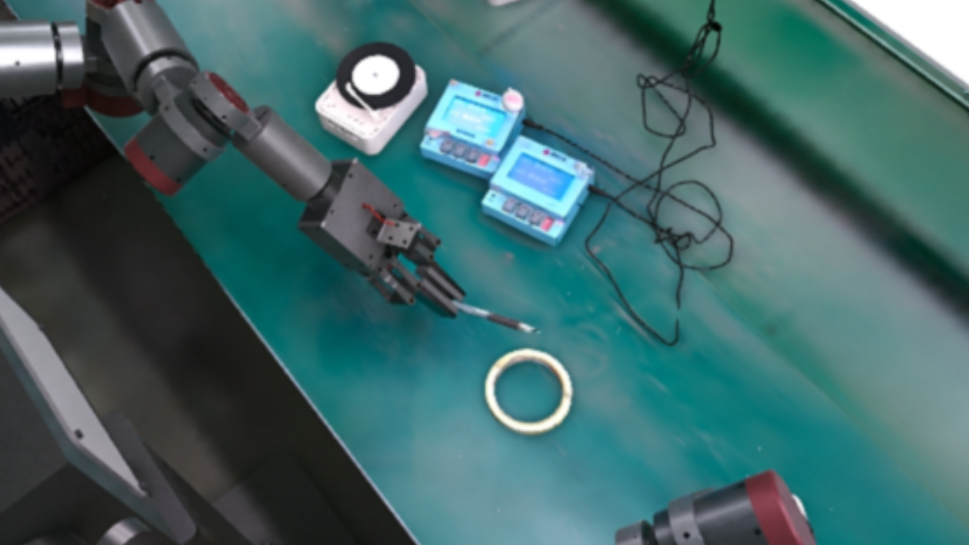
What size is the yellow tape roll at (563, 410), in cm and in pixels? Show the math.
True size ≈ 9.7 cm
Edge pixels: (528, 349), (528, 434)
Size in the image = 434 - 349 = 85 px
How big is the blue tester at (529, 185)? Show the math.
True size ≈ 10.7 cm
Edge pixels: (496, 170), (577, 208)
Size in the image = √((577 - 496)² + (208 - 170)²) = 89 px
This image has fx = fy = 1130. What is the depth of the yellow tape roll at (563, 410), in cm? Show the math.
Depth = focal length × true size / size in the image = 1130 × 9.7 / 85 = 129.0 cm
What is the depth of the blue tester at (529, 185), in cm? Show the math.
Depth = focal length × true size / size in the image = 1130 × 10.7 / 89 = 135.9 cm
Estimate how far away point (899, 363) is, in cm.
124.2
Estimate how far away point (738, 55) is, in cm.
146.6
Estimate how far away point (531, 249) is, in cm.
136.2
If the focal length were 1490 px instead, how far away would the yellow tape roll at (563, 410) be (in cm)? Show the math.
Depth = focal length × true size / size in the image = 1490 × 9.7 / 85 = 170.0 cm
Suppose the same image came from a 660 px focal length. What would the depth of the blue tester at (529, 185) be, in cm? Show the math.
Depth = focal length × true size / size in the image = 660 × 10.7 / 89 = 79.3 cm
